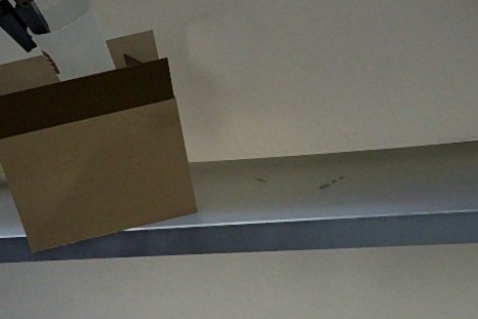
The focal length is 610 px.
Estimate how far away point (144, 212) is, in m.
0.677
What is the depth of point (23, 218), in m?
0.660
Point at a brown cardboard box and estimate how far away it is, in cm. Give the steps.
Pixel: (62, 168)
Edges: (0, 162), (180, 119)
Span in pixels = sqrt((180 - 0)^2 + (162 - 119)^2) = 185 px
True span ≈ 19.1 cm
Depth = focal length * true span / span in pixels = 610 * 19.1 / 185 = 63.0 cm
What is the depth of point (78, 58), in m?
0.615
